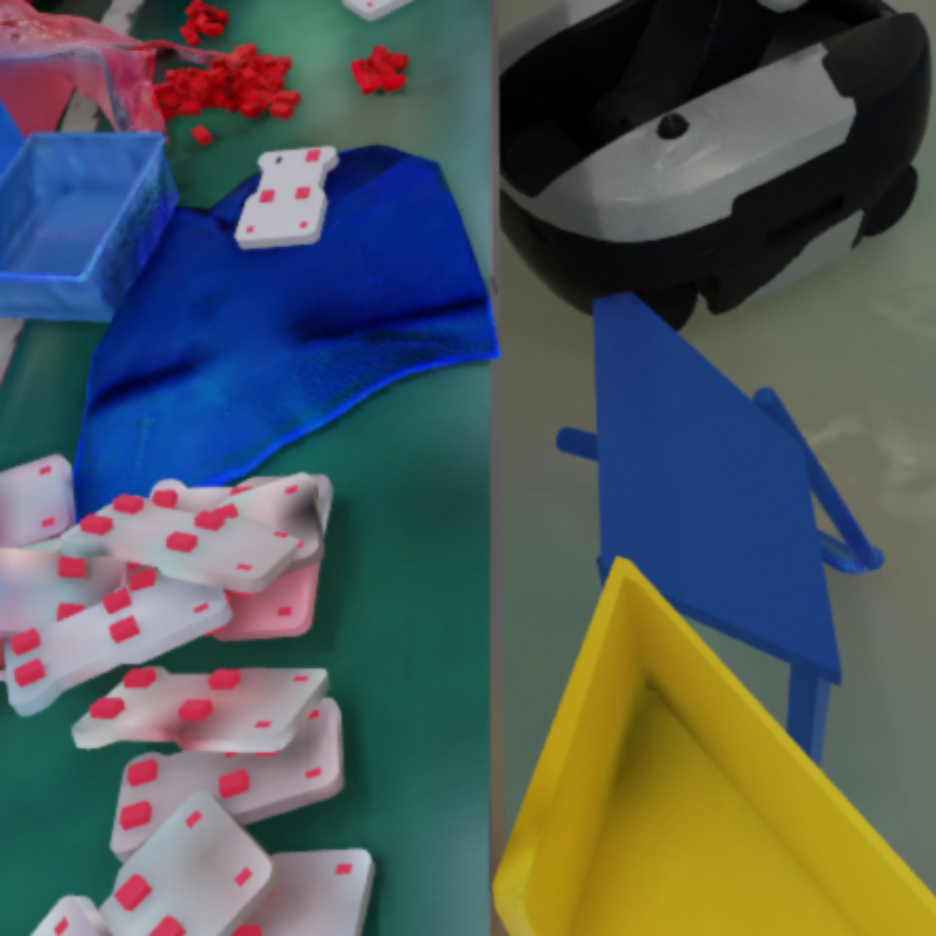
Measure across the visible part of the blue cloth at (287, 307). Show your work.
Physical size ≈ 32.5 cm
Endpoints: (86, 394), (465, 231)
Size in pixels = √((465 − 86)² + (394 − 231)²) = 413 px
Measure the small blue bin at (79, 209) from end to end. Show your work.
Physical size ≈ 19.7 cm
Endpoints: (7, 318), (135, 133)
Size in pixels = √((135 − 7)² + (318 − 133)²) = 225 px
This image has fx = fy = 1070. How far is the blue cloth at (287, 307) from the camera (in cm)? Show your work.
Distance from the camera = focal length × physical size ÷ size in pixels = 1070 × 32.5 ÷ 413 = 84.2 cm
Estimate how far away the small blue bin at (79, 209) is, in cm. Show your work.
Distance from the camera = focal length × physical size ÷ size in pixels = 1070 × 19.7 ÷ 225 = 93.7 cm
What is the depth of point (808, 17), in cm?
193.4
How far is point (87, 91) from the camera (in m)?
1.086
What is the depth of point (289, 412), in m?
0.794
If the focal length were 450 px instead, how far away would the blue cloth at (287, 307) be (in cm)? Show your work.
Distance from the camera = focal length × physical size ÷ size in pixels = 450 × 32.5 ÷ 413 = 35.4 cm
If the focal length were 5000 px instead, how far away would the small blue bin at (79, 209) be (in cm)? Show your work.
Distance from the camera = focal length × physical size ÷ size in pixels = 5000 × 19.7 ÷ 225 = 437.8 cm
